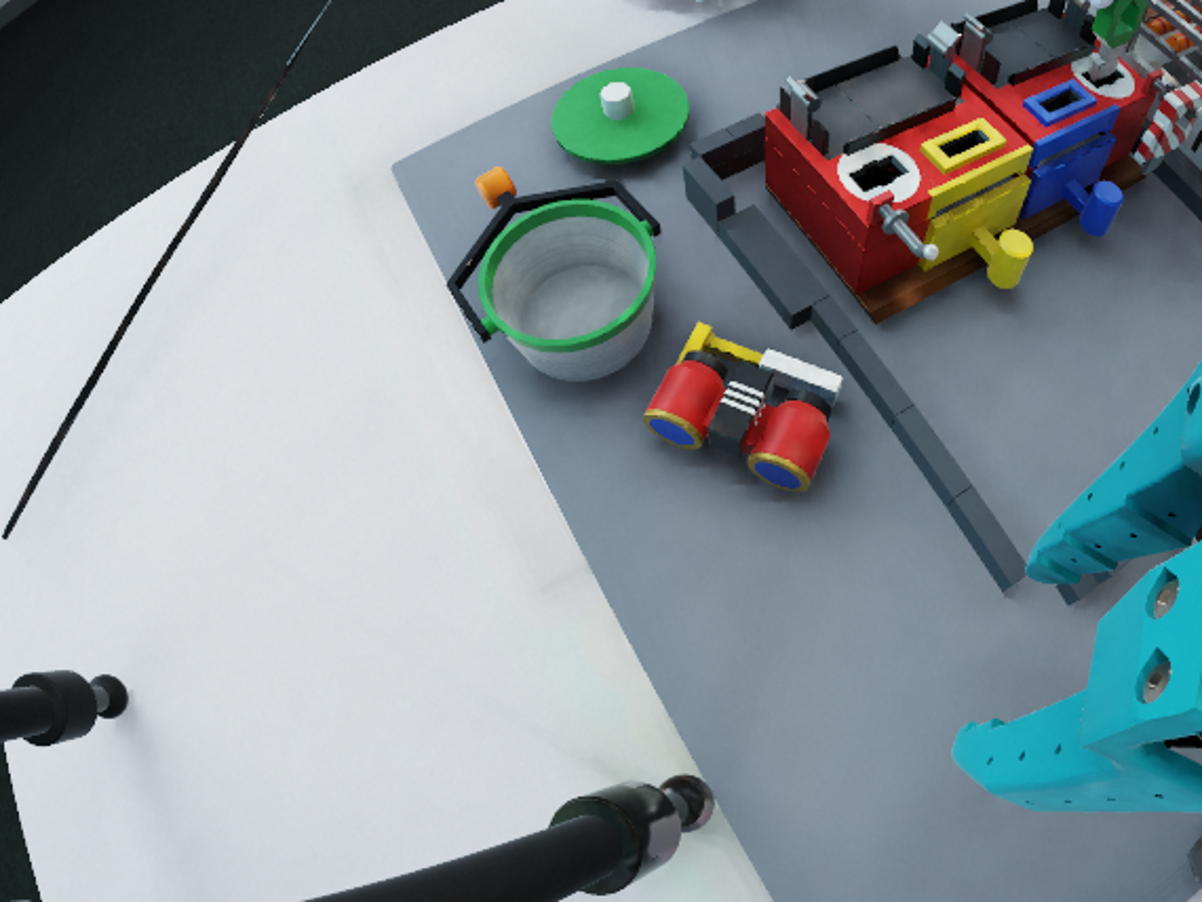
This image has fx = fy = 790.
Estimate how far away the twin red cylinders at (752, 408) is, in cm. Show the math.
True span ≈ 5.3 cm
Edge pixels: (666, 373), (828, 439)
Apparent span = √((828 − 666)² + (439 − 373)²) = 175 px
Depth = focal length × true span ÷ apparent span = 790 × 5.3 ÷ 175 = 23.9 cm
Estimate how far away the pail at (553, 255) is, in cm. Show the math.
True span ≈ 6.4 cm
Edge pixels: (540, 370), (562, 189)
Apparent span = √((562 − 540)² + (370 − 189)²) = 182 px
Depth = focal length × true span ÷ apparent span = 790 × 6.4 ÷ 182 = 27.8 cm
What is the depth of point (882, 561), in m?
0.223
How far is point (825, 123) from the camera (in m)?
0.248
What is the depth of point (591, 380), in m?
0.267
